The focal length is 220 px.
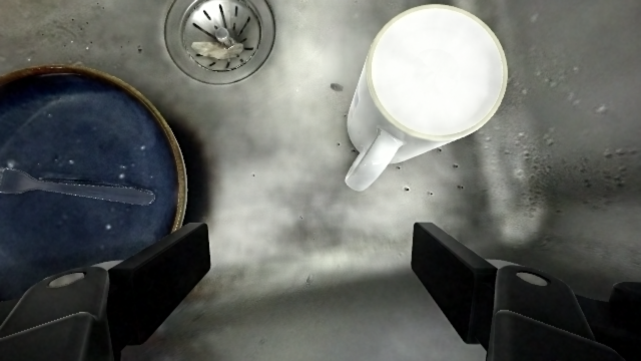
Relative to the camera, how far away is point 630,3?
0.124 m

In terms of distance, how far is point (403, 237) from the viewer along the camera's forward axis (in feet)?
0.678

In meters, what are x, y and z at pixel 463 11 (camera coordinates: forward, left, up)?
(0.125, -0.082, 0.097)

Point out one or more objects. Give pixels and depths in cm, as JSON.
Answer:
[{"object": "fork", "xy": [127, 194], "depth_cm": 19.0}, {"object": "sink drain strainer", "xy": [199, 25], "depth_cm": 24.0}, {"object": "food scrap", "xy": [238, 47], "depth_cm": 24.6}, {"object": "white cup", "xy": [429, 55], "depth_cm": 12.7}]

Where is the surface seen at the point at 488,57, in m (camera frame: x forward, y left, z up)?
(0.126, -0.097, 0.071)

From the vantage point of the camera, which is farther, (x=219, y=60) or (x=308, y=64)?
(x=219, y=60)

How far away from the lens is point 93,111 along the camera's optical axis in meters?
0.200

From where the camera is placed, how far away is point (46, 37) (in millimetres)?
220

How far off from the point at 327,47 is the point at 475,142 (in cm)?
17.8

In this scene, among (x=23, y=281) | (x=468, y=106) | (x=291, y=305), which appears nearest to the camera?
(x=468, y=106)

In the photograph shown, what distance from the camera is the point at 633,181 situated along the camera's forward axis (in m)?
0.133

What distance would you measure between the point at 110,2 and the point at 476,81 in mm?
345

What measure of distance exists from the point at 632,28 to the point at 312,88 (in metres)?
0.210

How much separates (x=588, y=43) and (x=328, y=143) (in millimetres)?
193

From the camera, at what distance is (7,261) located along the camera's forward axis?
190mm

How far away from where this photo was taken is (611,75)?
0.446 ft

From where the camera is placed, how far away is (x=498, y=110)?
0.209m

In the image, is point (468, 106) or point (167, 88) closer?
point (468, 106)
